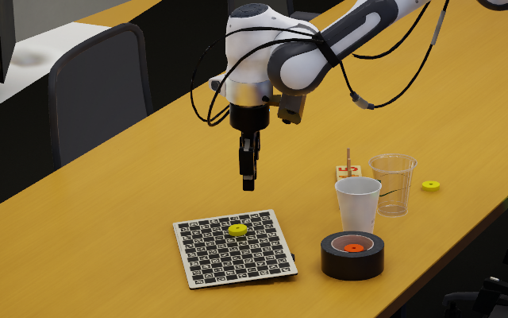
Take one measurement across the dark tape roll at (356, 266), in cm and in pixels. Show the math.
Physical size ≈ 11.6 cm
Opposite edges: (320, 256), (383, 256)
Size in the image = 383 − 320 = 63 px
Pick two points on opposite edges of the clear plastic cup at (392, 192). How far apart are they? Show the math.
Physical size ≈ 13.0 cm
Opposite edges: (392, 153), (392, 217)
Size in the image = 217 − 153 = 64 px
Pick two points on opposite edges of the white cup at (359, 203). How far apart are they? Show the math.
Physical size ≈ 7.4 cm
Opposite edges: (338, 202), (376, 205)
Size in the image = √((376 − 338)² + (205 − 202)²) = 38 px
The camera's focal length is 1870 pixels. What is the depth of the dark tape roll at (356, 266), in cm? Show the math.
Depth = focal length × physical size / size in the image = 1870 × 11.6 / 63 = 344.3 cm
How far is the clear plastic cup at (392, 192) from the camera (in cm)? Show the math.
Depth = focal length × physical size / size in the image = 1870 × 13.0 / 64 = 379.8 cm
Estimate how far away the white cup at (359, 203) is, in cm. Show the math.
Depth = focal length × physical size / size in the image = 1870 × 7.4 / 38 = 364.2 cm
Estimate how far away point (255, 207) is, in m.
3.733
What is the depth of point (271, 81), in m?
3.348
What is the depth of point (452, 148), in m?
4.010
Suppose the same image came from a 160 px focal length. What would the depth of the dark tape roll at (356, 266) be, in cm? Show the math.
Depth = focal length × physical size / size in the image = 160 × 11.6 / 63 = 29.5 cm
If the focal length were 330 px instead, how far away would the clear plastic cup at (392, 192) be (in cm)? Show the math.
Depth = focal length × physical size / size in the image = 330 × 13.0 / 64 = 67.0 cm
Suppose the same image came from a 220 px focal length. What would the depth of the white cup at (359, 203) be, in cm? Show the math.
Depth = focal length × physical size / size in the image = 220 × 7.4 / 38 = 42.8 cm
